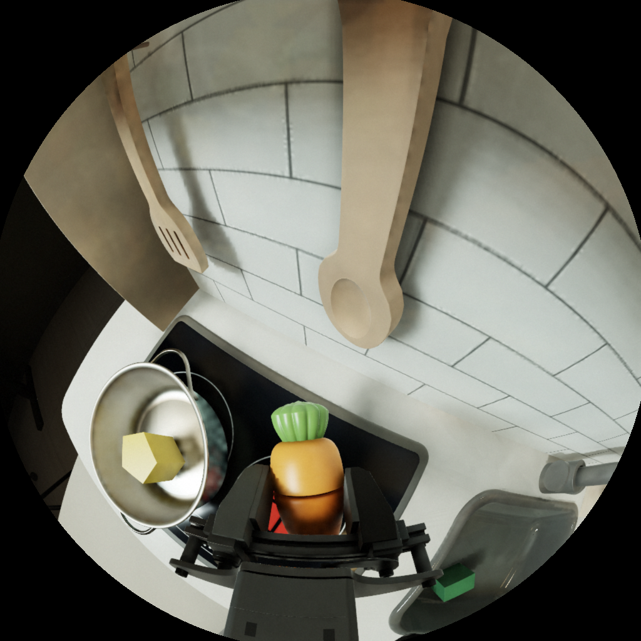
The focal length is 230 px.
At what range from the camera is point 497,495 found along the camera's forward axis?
0.380 feet

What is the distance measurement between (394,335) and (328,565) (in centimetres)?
11.1

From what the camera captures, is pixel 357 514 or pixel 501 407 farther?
pixel 501 407

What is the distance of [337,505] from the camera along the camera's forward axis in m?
0.083

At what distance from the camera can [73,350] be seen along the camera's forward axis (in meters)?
0.755

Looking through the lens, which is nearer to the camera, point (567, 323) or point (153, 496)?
point (567, 323)

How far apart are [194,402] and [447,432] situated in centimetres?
19.6

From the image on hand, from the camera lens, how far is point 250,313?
0.209 m

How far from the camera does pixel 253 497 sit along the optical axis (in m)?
0.072

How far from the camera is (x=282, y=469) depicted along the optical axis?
8.8cm

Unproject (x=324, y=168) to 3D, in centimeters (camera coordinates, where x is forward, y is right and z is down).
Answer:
(6.4, 0.1, -5.0)

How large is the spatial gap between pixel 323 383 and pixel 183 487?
0.154 metres

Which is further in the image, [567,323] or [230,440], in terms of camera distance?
[230,440]

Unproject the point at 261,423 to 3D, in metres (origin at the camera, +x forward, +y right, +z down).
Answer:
(0.163, -0.046, 0.081)

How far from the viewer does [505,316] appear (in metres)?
0.069

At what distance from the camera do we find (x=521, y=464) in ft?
0.428

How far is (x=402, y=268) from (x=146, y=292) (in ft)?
0.697

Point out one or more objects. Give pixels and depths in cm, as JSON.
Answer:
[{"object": "pot", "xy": [121, 397], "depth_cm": 13.6}, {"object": "wooden slotted spatula", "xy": [185, 255], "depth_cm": 12.0}, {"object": "wooden spoon", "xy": [382, 146], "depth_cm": 3.3}, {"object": "yellow block", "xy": [161, 451], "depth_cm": 12.0}]
